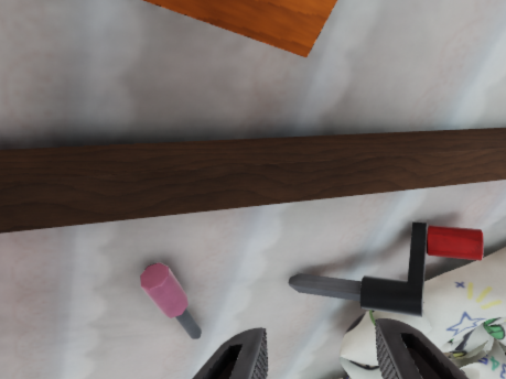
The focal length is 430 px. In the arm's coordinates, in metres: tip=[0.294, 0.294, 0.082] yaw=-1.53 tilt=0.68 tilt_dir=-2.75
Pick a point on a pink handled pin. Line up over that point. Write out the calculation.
Pink handled pin: at (168, 290)
Spot straight below the gripper: (238, 103)
Offset right in the picture ≈ -0.049 m
Offset up in the picture ≈ -0.081 m
Picture right, in the arm's axes = (cos(yaw), sin(yaw)) = (cos(-1.53), sin(-1.53)) = (0.041, -0.999)
Picture up, in the arm's axes = (-sin(yaw), cos(yaw)) = (0.999, 0.041)
Move = offset right × picture right + offset up × picture up = -0.049 × (0.041, -0.999) + (-0.081) × (0.999, 0.041) = (-0.083, 0.046) m
Goal = tip + move = (0.294, 0.294) + (-0.083, 0.046) = (0.211, 0.340) m
Length of the move = √((-0.083)² + 0.046²) = 0.095 m
Lined up before moving (within 0.02 m)? 0.095 ≥ 0.02, so no
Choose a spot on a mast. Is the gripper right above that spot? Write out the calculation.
Mast: at (87, 182)
Spot straight below the gripper: (238, 103)
Offset right in the picture ≈ -0.053 m
Offset up in the picture ≈ -0.001 m
Picture right, in the arm's axes = (cos(yaw), sin(yaw)) = (cos(-1.53), sin(-1.53)) = (0.041, -0.999)
Picture up, in the arm's axes = (-sin(yaw), cos(yaw)) = (0.999, 0.041)
Move = offset right × picture right + offset up × picture up = -0.053 × (0.041, -0.999) + (-0.001) × (0.999, 0.041) = (-0.003, 0.053) m
Goal = tip + move = (0.294, 0.294) + (-0.003, 0.053) = (0.291, 0.347) m
Length of the move = √((-0.003)² + 0.053²) = 0.053 m
Lined up (within 0.02 m)? 0.053 ≥ 0.02, so no
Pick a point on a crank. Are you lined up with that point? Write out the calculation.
Crank: at (387, 298)
Spot straight below the gripper: (238, 103)
Offset right in the picture ≈ 0.051 m
Offset up in the picture ≈ -0.113 m
Picture right, in the arm's axes = (cos(yaw), sin(yaw)) = (cos(-1.53), sin(-1.53)) = (0.041, -0.999)
Picture up, in the arm's axes = (-sin(yaw), cos(yaw)) = (0.999, 0.041)
Move = offset right × picture right + offset up × picture up = 0.051 × (0.041, -0.999) + (-0.113) × (0.999, 0.041) = (-0.111, -0.056) m
Goal = tip + move = (0.294, 0.294) + (-0.111, -0.056) = (0.183, 0.238) m
Length of the move = √((-0.111)² + (-0.056)²) = 0.124 m
Lined up (within 0.02 m)? 0.124 ≥ 0.02, so no
